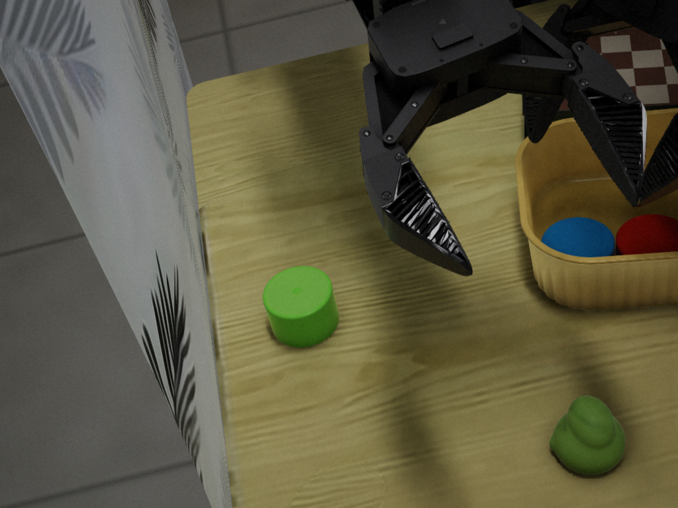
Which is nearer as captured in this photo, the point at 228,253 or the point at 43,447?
the point at 228,253

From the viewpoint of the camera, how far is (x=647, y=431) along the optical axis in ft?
2.373

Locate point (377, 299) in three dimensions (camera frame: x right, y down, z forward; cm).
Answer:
(3.1, 3.6, 84.9)

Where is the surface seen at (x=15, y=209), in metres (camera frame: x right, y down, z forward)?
(-0.663, -0.092, 2.194)

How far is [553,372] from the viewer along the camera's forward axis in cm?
77.0

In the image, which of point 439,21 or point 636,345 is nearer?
point 439,21

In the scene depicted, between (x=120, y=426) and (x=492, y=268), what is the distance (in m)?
1.057

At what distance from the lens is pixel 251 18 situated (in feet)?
8.365

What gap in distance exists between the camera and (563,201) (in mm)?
887

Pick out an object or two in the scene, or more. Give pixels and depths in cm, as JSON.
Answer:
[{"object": "small green toy", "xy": [588, 446], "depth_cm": 69.4}, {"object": "green cylinder", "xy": [314, 316], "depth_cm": 80.4}]

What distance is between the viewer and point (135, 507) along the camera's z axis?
1.638 meters

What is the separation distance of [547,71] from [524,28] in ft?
0.114

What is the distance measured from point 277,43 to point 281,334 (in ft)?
5.671

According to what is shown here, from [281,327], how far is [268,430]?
0.082m

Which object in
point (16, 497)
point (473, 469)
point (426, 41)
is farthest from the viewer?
point (16, 497)

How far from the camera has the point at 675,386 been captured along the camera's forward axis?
0.745 m

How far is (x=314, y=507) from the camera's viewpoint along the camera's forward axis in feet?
2.380

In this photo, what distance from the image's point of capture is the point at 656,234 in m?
0.794
